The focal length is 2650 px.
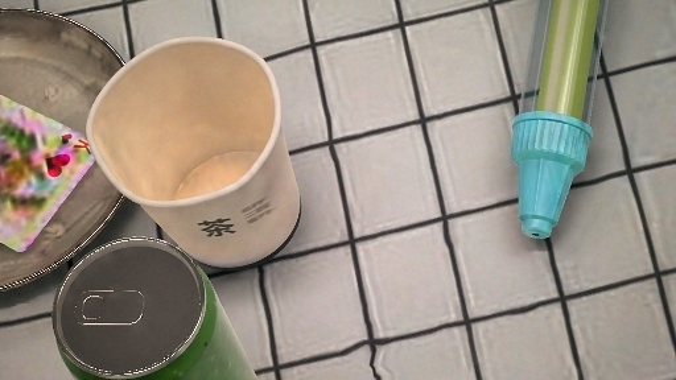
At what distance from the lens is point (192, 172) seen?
1.069 m

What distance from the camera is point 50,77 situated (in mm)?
1111

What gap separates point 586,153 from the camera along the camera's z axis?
1.029 metres

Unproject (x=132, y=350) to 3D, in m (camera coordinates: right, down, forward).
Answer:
(-0.068, 0.053, 0.879)

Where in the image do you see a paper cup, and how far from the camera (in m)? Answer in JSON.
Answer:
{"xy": [168, 114], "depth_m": 1.037}

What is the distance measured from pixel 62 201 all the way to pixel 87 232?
0.073ft

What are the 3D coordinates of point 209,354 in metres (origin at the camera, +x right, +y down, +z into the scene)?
(-0.043, 0.055, 0.887)

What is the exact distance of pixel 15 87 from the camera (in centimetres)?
111.2

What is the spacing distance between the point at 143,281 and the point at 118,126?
136mm

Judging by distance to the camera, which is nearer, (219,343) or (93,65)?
(219,343)

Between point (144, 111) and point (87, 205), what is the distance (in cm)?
6.7

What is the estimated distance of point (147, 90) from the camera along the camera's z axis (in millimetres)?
1020

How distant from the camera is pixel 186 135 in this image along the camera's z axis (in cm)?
105.2

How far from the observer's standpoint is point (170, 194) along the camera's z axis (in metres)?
1.062

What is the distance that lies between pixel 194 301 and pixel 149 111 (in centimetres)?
16.1

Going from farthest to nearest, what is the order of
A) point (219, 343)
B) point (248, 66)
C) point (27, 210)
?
point (27, 210)
point (248, 66)
point (219, 343)

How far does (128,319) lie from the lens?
34.81 inches
